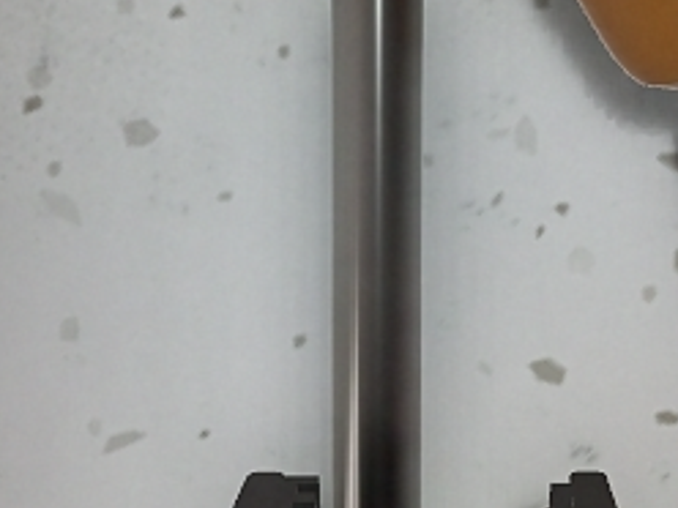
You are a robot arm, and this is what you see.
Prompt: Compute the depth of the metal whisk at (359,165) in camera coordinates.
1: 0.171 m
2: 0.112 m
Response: 1

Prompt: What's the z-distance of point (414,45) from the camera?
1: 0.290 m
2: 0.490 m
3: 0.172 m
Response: 3

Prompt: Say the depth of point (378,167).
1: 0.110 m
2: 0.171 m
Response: 2

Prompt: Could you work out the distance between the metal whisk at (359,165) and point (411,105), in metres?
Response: 0.009 m

